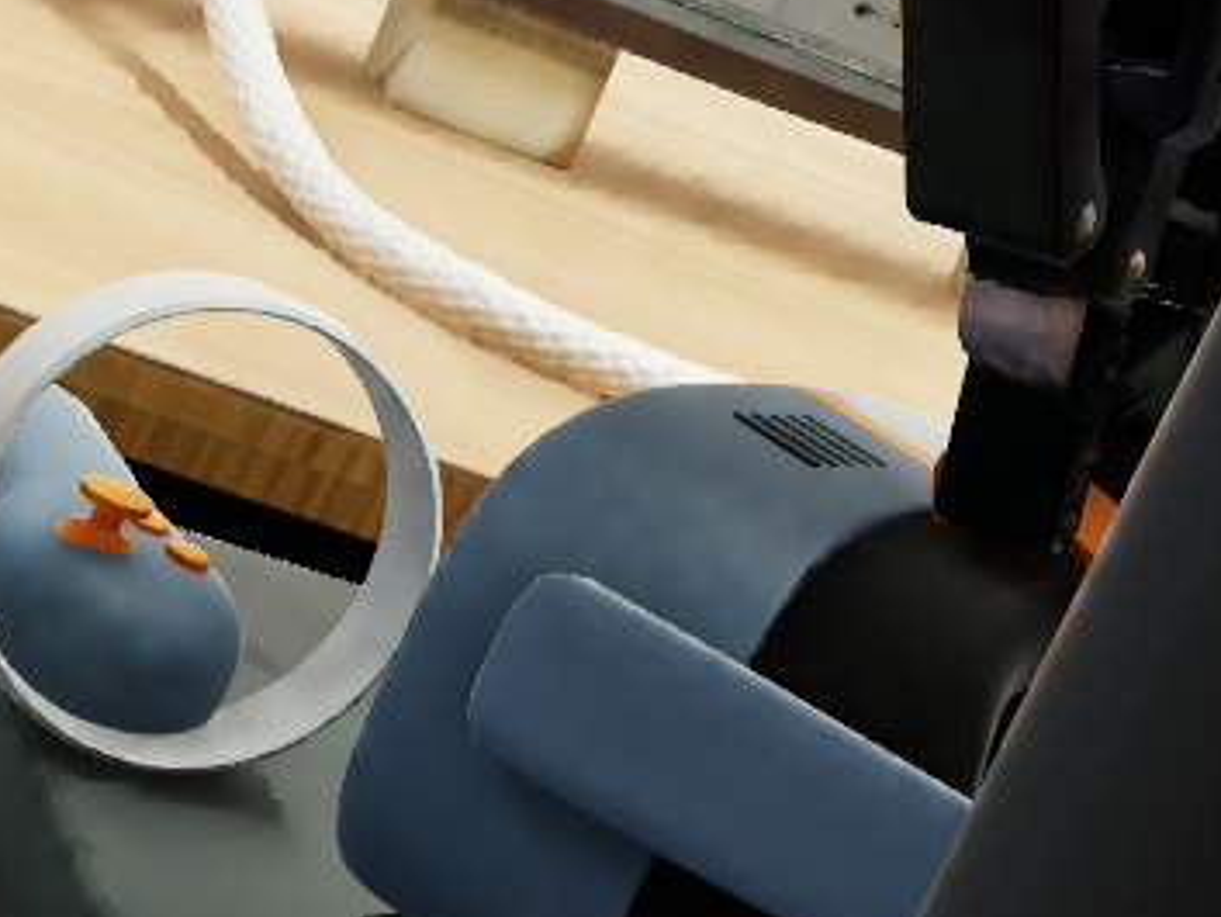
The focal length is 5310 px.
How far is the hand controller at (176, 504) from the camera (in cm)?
98.3
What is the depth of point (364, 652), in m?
0.980
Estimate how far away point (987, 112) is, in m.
0.750
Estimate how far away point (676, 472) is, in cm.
77.3
